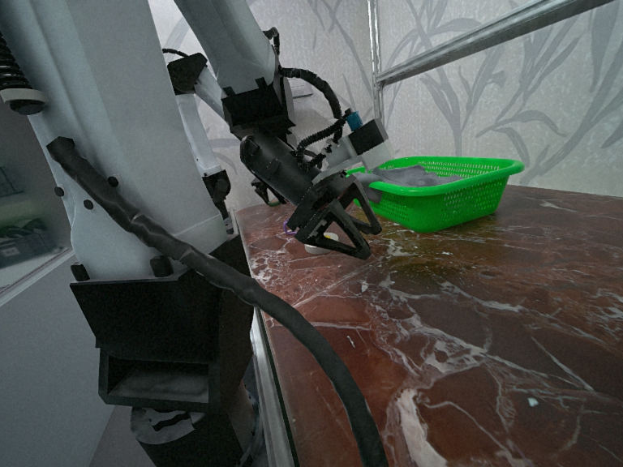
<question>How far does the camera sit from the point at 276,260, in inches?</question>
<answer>19.3 in.</answer>
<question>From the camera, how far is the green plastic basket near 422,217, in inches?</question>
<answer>18.6 in.</answer>
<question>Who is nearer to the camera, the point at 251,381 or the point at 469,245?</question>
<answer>The point at 251,381.</answer>
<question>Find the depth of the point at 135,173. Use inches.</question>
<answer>4.1 in.</answer>
